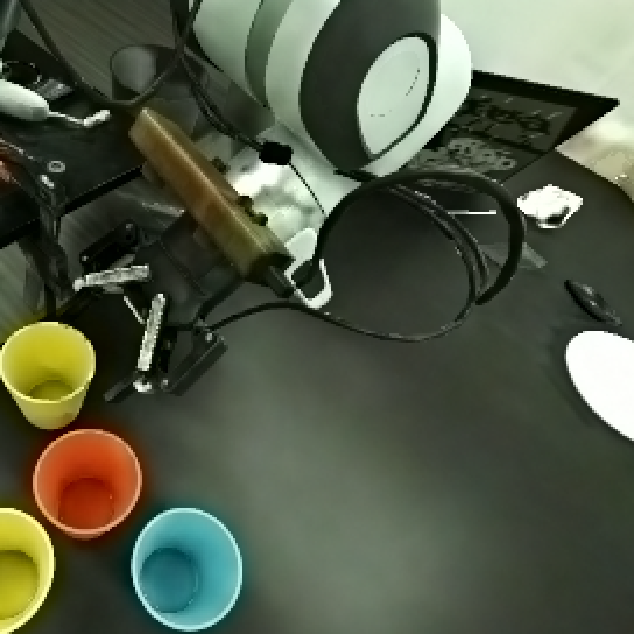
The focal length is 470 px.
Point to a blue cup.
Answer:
[203,560]

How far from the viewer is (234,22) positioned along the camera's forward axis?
0.938 ft

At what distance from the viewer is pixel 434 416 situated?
59.2cm

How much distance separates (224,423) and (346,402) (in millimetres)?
144

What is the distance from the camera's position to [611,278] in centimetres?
91.1

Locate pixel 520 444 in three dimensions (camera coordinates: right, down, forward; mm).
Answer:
(200, 152, 621)

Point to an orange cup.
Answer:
[87, 497]

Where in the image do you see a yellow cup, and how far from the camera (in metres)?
[33,367], 0.375 metres

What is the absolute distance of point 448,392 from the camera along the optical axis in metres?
0.62

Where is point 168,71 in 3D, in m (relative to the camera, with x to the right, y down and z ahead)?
(-0.070, -0.106, 0.207)

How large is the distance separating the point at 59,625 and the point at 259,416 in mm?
264

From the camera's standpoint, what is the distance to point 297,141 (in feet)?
1.11

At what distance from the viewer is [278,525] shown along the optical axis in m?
0.43

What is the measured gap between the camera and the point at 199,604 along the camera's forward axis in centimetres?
33.4

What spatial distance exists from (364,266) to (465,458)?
271 mm

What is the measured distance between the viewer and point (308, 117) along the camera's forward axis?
285 millimetres
